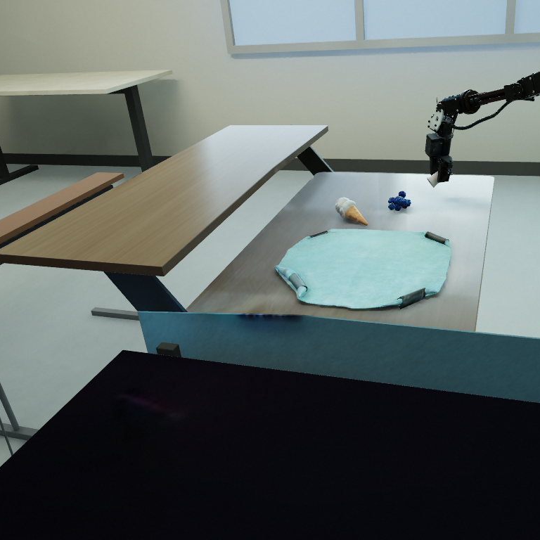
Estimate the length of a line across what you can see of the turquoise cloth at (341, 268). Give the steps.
Actual span ~ 30.7 cm
Edge pixels: (274, 267), (447, 270)
Span in the image = sqrt((447 - 274)**2 + (270 - 267)**2) = 173 px
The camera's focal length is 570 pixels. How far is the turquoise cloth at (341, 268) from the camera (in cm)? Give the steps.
Depth = focal length * actual span / span in the image = 570 * 30.7 / 173 = 101.2 cm
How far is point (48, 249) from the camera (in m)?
0.883
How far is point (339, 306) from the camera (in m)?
0.918
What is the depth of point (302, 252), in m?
1.112
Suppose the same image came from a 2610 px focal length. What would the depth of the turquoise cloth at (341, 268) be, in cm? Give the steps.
Depth = focal length * actual span / span in the image = 2610 * 30.7 / 173 = 463.2 cm
